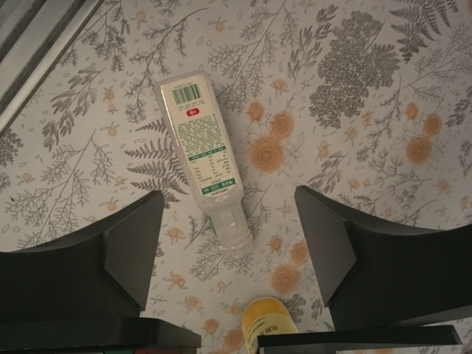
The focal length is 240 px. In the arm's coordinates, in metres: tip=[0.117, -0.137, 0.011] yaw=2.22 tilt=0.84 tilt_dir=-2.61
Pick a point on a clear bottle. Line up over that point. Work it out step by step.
Clear bottle: pixel (206, 174)
Where the gripper would land: (218, 173)
Gap right in the picture ~ -0.012 m
Gap up in the picture ~ -0.001 m
Picture right, in the arm's axes = (cos(yaw), sin(yaw)) = (cos(2.22), sin(2.22)) = (-0.605, 0.797)
Picture up, in the arm's axes = (-sin(yaw), cos(yaw)) = (-0.797, -0.605)
Move = gap right * picture right + gap up * picture up = -0.012 * (-0.605, 0.797) + (-0.001) * (-0.797, -0.605) = (0.008, -0.009) m
New position = tip + move = (0.117, -0.137) + (0.008, -0.009) = (0.125, -0.146) m
Distance to move = sqrt(0.008**2 + (-0.009)**2) = 0.012 m
Lined up before the move (within 0.02 m)? 0.012 < 0.02, so yes
